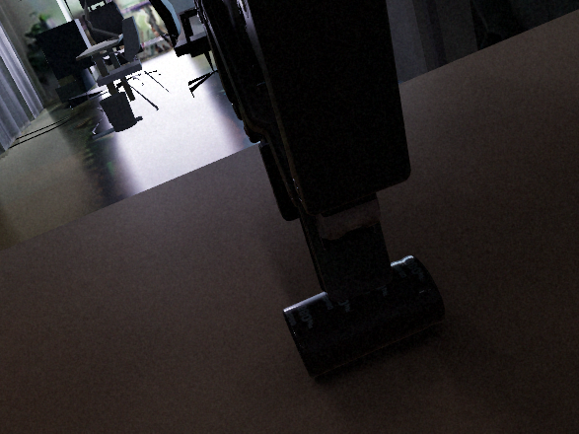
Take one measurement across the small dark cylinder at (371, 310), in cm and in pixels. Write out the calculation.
Real size ≈ 6.1 cm
Opposite edges: (296, 344), (435, 283)
Size in pixels = √((435 - 296)² + (344 - 283)²) = 152 px
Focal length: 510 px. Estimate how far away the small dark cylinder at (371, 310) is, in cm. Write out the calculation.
Depth = focal length × real size / size in pixels = 510 × 6.1 / 152 = 20.5 cm
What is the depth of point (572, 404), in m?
0.168
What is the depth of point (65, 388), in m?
0.274
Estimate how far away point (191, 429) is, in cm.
21.7
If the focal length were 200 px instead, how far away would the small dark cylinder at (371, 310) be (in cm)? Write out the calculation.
Depth = focal length × real size / size in pixels = 200 × 6.1 / 152 = 8.0 cm
